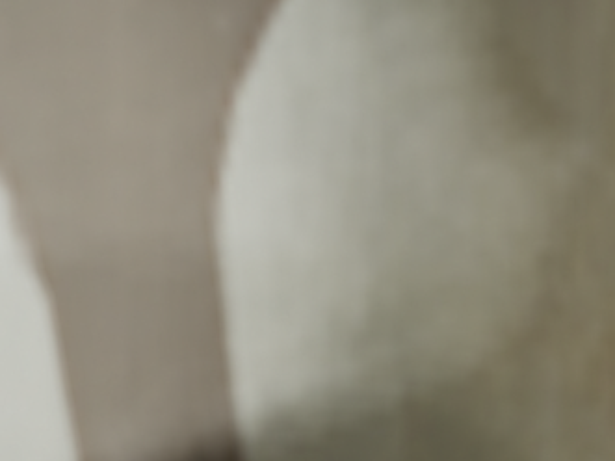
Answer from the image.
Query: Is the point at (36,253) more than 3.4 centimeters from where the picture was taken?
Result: No
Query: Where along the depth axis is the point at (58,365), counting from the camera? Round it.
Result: 2 centimeters
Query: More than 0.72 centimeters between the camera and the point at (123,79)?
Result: Yes
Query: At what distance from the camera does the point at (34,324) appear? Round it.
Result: 2 centimeters
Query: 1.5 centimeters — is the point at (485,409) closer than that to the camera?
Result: No
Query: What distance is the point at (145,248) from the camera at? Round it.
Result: 2 centimeters
